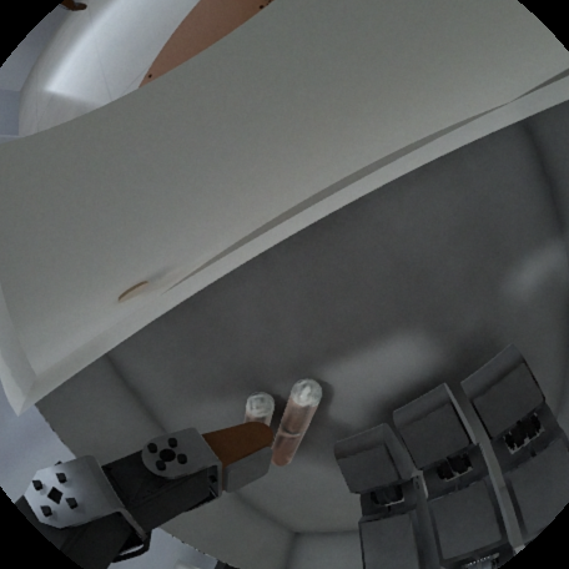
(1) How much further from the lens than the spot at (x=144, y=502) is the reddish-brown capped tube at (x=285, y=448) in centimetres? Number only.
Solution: 7.0
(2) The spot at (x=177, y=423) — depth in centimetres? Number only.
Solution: 16.0
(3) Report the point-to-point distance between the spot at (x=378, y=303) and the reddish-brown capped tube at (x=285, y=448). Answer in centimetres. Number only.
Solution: 9.6
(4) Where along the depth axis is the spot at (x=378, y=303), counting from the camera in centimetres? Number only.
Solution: 9.7
